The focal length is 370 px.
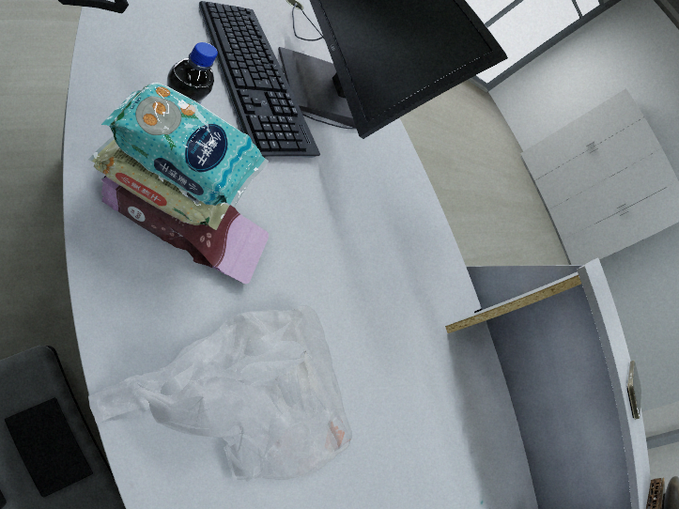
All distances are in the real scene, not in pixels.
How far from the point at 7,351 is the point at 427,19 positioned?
4.209ft

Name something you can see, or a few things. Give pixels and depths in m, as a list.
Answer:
- white plastic bag [242,402]: 0.347 m
- teal snack packet [191,153]: 0.313 m
- black monitor [425,38]: 0.549 m
- black keyboard [256,72]: 0.637 m

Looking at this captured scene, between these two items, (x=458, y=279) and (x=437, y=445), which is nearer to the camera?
(x=437, y=445)

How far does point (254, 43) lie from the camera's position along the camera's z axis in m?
0.67

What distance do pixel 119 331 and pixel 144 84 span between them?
1.266ft

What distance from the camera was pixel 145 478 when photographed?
294mm

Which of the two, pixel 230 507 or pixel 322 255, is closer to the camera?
pixel 230 507

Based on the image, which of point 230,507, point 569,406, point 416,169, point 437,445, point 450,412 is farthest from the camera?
point 416,169

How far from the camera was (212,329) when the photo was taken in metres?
0.42

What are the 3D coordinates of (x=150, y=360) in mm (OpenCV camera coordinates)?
(-204, 113, 354)

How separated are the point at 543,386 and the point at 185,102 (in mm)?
848

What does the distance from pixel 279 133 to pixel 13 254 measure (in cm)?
93.1

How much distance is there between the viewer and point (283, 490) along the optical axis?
0.38 m

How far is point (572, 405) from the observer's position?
0.66 meters

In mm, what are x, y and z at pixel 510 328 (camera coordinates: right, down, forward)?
(390, 164, 774)

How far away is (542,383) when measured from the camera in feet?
2.34

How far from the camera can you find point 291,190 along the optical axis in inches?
23.30

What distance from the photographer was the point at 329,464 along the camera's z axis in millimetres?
432
